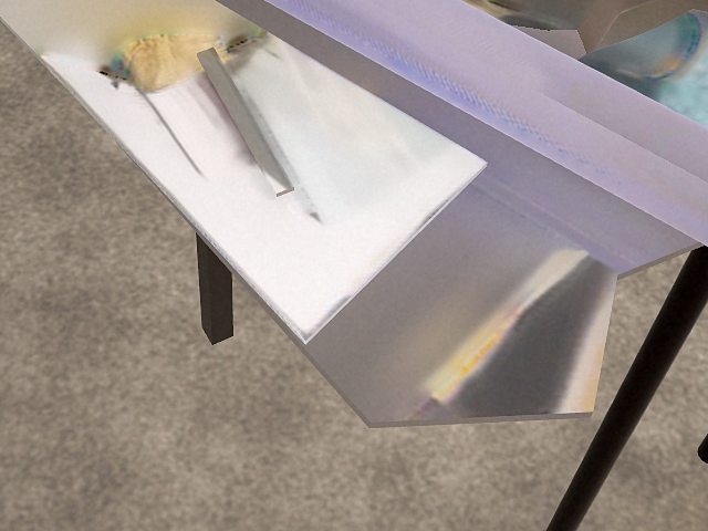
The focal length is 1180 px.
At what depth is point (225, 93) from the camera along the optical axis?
103.6 centimetres

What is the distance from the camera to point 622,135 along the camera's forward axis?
93.0cm

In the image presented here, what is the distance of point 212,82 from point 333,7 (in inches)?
4.93

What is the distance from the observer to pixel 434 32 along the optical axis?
0.989 meters

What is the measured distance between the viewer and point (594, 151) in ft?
3.090

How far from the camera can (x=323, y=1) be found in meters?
1.030

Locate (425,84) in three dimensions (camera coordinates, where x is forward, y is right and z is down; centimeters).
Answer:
(101.6, 6.1, -15.6)

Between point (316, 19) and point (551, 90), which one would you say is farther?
point (316, 19)

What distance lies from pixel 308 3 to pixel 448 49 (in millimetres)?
142

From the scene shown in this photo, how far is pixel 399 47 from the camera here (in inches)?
39.57

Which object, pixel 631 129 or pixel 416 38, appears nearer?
pixel 631 129

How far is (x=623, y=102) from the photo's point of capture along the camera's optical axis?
93.9cm

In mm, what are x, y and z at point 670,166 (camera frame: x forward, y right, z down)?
(916, 246, -77)

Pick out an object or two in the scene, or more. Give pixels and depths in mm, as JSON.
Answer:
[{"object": "grey strip", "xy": [232, 93], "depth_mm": 1036}]

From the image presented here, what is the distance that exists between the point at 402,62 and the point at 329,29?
0.080 meters

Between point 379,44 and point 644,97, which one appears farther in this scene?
point 379,44

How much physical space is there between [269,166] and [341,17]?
0.149 meters

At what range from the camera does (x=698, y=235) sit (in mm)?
929
